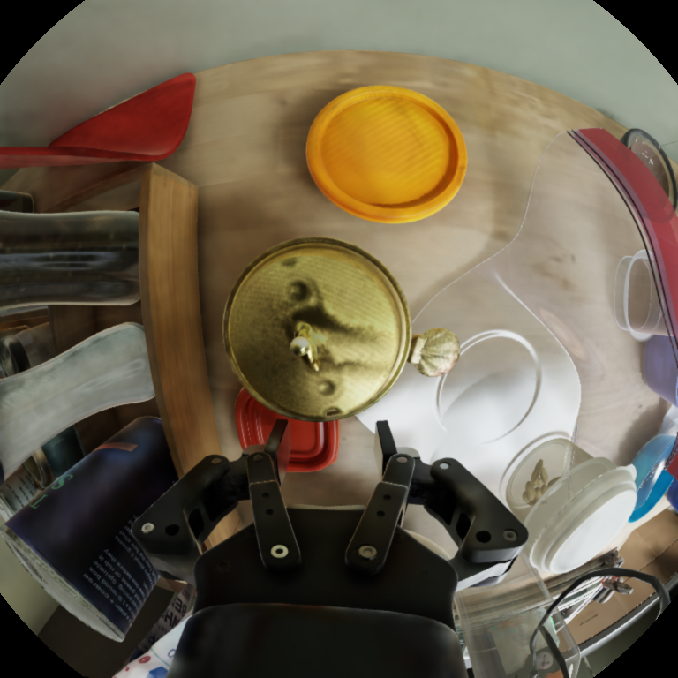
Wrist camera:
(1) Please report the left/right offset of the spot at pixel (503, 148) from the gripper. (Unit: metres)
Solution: 0.114 metres right
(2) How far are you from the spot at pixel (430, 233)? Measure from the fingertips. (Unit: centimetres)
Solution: 13.3 centimetres
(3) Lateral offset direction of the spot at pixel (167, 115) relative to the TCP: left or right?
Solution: Left
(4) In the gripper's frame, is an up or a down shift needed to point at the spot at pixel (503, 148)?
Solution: Up
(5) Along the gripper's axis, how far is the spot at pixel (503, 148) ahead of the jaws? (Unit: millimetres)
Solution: 15 millimetres
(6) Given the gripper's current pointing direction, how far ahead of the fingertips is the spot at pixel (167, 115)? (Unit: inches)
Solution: 0.7 inches
